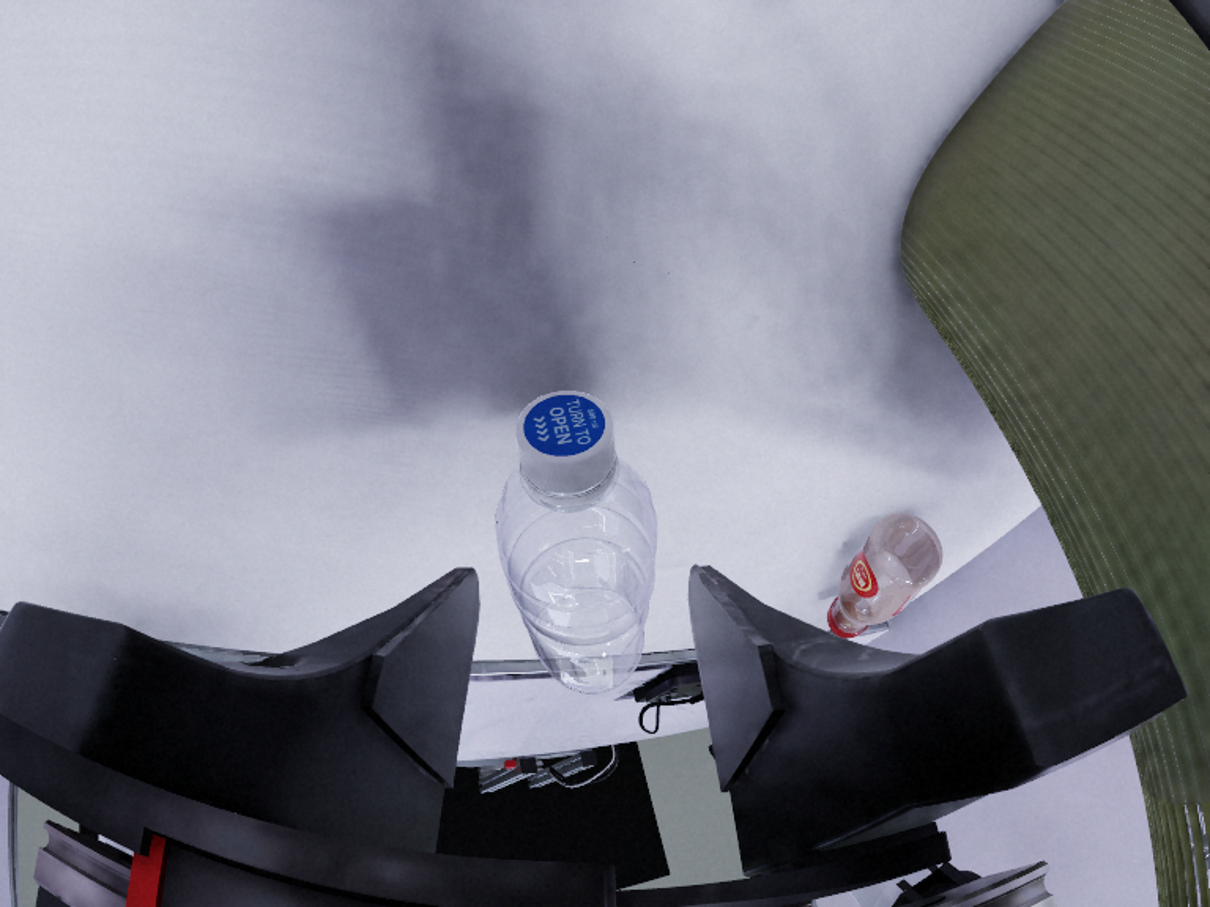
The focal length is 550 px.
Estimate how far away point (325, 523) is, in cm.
23.2
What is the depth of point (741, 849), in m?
0.096
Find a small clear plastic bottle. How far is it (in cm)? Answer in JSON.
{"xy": [887, 577], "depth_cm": 33.4}
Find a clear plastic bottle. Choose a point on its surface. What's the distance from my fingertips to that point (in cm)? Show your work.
Where the fingertips would meet: pixel (581, 564), depth ≈ 13.9 cm
Clear plastic bottle: pixel (553, 561), depth ≈ 18.3 cm
Forward = object depth - fingertip depth = 18.3 - 13.9 = 4.4 cm
Right of the fingertips ≈ -1.1 cm
Down from the fingertips ≈ 0.8 cm
Straight-line distance = sqrt(forward^2 + right^2 + down^2) = sqrt(4.4^2 + (-1.1)^2 + 0.8^2) = 4.6 cm
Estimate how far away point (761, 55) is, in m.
0.115
